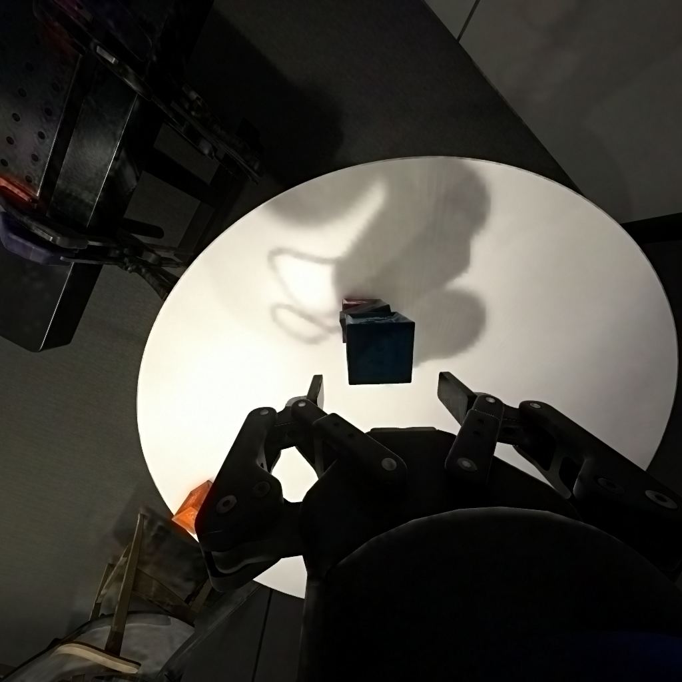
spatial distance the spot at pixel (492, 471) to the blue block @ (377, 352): 0.111 m
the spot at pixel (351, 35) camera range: 0.761 m
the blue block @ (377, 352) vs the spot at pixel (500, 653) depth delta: 0.153 m
